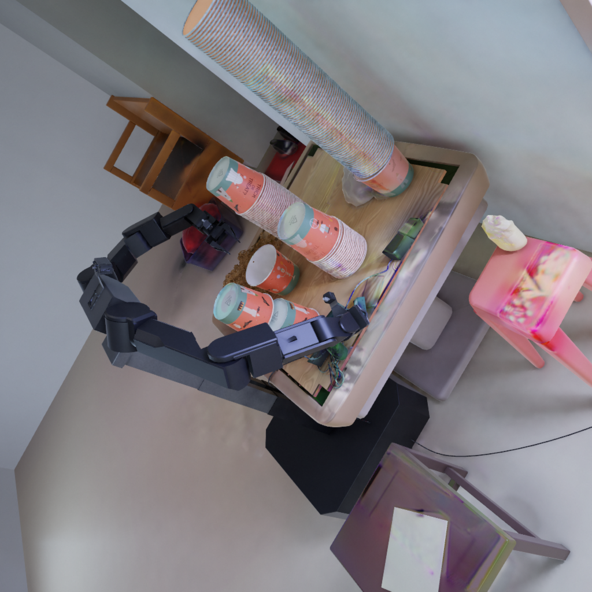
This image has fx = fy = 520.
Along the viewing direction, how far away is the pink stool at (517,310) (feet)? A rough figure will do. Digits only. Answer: 5
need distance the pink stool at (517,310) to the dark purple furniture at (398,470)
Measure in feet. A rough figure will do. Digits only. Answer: 2
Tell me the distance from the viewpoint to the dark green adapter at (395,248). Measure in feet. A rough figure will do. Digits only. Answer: 5
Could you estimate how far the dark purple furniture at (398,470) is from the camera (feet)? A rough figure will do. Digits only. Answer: 6
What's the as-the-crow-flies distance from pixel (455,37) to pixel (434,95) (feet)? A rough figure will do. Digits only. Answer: 1
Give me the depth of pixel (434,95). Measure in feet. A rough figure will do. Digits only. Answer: 5
